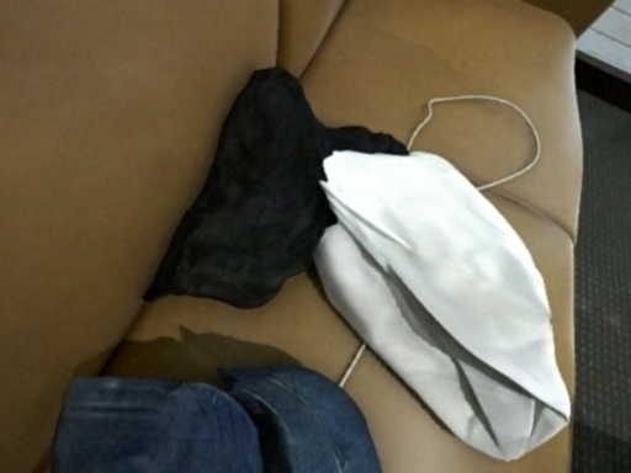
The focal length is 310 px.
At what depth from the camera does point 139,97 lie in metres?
0.191

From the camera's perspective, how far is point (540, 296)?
8.42 inches

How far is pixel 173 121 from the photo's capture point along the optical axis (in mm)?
225

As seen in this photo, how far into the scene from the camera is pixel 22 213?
0.151 meters

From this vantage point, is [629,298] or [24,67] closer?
[24,67]

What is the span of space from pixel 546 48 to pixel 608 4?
0.181 metres

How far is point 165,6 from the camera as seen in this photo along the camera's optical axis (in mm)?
188

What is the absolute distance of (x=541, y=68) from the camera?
0.620 m

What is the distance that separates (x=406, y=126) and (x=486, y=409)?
0.399 meters

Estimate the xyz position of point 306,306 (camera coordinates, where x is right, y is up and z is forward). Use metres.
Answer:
(-0.010, -0.073, 0.323)

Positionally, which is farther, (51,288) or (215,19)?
(215,19)

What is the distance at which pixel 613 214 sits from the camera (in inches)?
45.77

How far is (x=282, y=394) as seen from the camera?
18.6 cm

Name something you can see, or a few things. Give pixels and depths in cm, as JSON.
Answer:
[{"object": "white cloth", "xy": [431, 266], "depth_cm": 25.5}, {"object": "black cloth", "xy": [269, 125], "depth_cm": 27.5}]

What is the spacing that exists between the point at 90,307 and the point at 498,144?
0.561 meters

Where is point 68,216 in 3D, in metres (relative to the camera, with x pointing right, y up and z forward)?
(-0.140, 0.012, 0.174)

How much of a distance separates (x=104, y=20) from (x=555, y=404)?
373 mm

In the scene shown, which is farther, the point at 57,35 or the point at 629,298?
the point at 629,298
